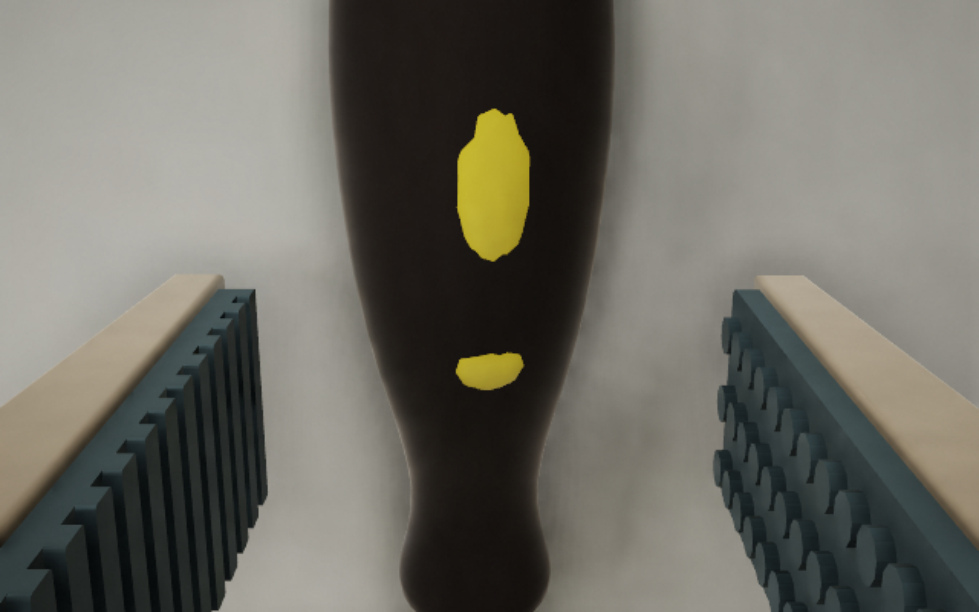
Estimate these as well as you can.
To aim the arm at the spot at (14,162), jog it 46 mm to the left and 17 mm up.
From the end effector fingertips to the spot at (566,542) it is 43 mm.
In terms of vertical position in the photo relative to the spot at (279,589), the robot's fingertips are further up.
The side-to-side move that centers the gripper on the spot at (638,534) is 18 mm to the right.
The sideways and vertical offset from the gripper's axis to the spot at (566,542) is 9 mm to the right and 31 mm down.
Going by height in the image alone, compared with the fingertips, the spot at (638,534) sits lower.
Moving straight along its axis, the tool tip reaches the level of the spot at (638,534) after 29 mm.
